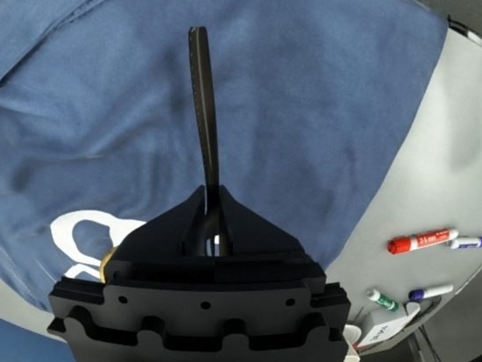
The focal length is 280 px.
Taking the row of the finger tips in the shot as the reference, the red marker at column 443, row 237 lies below it.
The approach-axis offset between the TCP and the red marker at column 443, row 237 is 109 millimetres.
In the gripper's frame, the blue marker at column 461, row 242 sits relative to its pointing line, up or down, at 131 millimetres down.
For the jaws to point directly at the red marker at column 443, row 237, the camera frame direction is down.
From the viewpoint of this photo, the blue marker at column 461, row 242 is 289 millimetres away.
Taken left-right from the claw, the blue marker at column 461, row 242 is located 362 millimetres right.
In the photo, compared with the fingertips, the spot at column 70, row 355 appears lower.
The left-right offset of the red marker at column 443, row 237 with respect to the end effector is 302 millimetres right.
